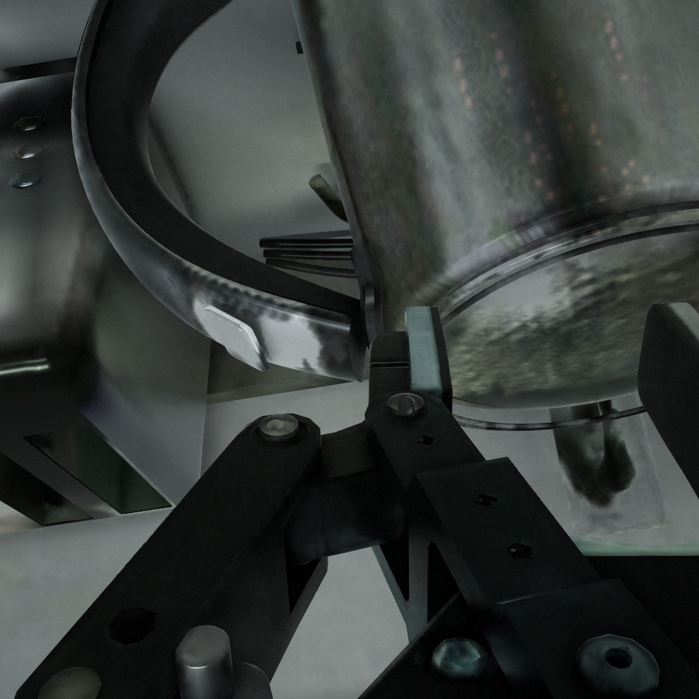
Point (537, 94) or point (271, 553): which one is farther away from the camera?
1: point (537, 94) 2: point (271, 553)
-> 1
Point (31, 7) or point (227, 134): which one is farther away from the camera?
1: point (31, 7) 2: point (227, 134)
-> 2
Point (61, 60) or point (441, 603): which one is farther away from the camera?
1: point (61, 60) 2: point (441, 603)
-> 1
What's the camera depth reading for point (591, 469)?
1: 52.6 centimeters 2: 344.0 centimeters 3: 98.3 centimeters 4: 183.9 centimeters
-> 1
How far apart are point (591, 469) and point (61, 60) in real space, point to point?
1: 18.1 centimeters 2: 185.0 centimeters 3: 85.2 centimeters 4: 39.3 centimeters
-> 4
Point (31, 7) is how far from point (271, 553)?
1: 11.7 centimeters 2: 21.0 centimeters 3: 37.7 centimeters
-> 3
